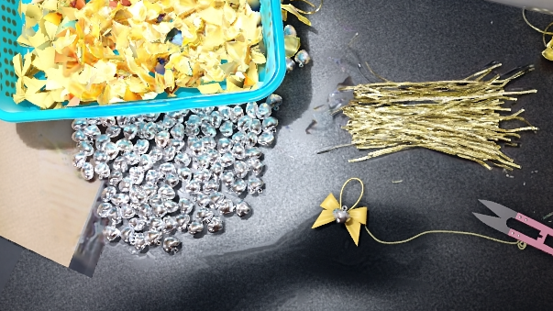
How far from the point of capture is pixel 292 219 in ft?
2.482

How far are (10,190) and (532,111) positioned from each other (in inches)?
21.16

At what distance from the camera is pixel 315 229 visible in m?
0.751

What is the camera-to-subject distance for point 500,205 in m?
0.729

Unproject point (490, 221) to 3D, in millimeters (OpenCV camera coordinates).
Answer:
(205, 63, 726)

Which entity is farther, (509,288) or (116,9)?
(116,9)

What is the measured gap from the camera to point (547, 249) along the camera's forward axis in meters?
0.711

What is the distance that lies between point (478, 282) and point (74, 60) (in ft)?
1.486

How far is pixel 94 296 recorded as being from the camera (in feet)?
2.512

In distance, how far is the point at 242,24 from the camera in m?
0.787

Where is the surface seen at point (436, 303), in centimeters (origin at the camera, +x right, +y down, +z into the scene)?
(15.2, 14.0, 71.8)

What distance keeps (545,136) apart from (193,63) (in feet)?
1.176

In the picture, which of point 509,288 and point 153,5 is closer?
point 509,288

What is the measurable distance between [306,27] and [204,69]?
117 mm

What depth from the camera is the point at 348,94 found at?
2.557 feet

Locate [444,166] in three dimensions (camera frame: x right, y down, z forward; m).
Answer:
(0.166, 0.011, 0.748)

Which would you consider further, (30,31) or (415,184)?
(30,31)

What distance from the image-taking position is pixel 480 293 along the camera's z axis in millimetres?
715

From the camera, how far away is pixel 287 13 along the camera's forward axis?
810 millimetres

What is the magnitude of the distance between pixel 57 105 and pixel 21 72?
0.168 feet

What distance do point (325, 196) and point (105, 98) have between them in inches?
9.43
